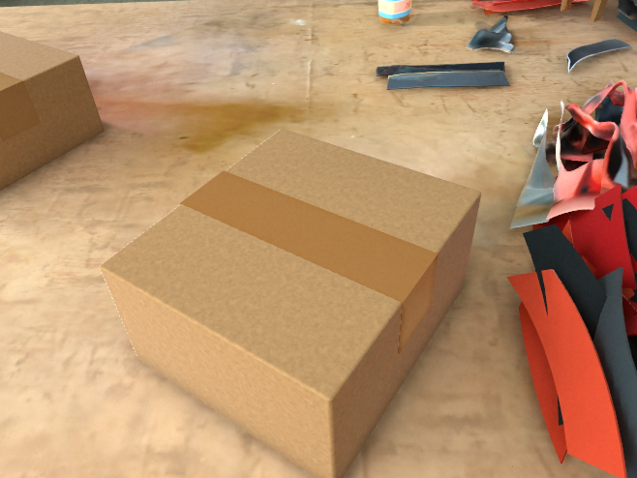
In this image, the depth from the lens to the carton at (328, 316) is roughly 312 mm.
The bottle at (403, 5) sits 869 mm from the camera.
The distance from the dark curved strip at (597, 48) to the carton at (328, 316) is 677 mm.
